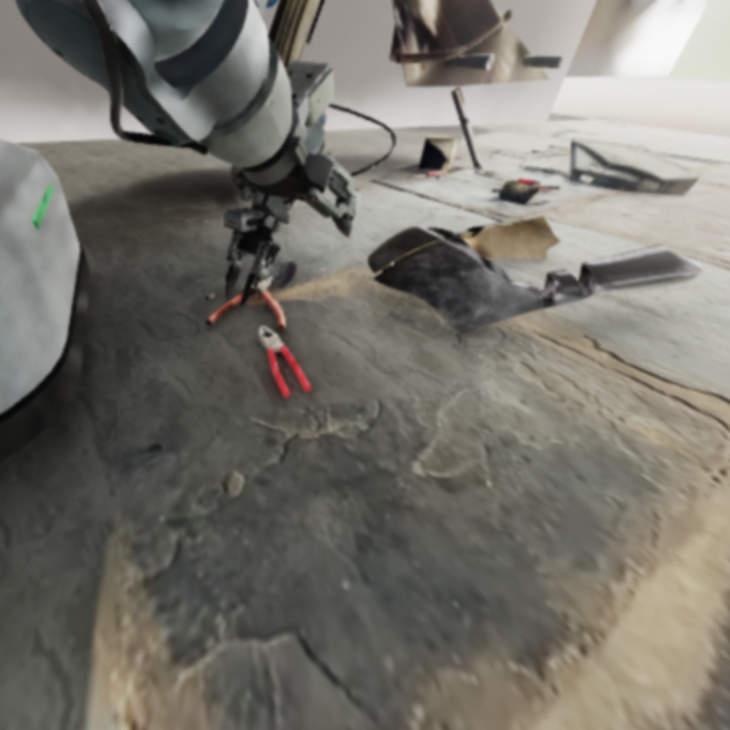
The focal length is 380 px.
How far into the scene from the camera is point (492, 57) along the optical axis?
1384 millimetres

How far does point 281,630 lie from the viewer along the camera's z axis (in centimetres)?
29.7

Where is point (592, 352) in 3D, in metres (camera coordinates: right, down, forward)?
(0.329, -0.018, 0.737)

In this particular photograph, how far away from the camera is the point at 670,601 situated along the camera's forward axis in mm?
416

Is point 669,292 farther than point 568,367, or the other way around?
point 669,292

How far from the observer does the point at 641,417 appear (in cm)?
62.2

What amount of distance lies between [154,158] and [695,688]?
2031 mm

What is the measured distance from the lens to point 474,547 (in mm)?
405

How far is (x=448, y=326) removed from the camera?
0.730m

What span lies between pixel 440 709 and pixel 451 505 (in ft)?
0.583

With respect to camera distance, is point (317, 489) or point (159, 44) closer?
point (159, 44)

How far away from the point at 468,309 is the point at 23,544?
660mm

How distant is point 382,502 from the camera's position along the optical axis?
1.369ft

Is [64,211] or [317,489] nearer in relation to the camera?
[317,489]

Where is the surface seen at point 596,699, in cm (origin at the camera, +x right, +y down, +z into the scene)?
(15.4, 24.9, 33.4)

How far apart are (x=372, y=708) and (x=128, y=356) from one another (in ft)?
1.664

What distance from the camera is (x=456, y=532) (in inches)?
16.23
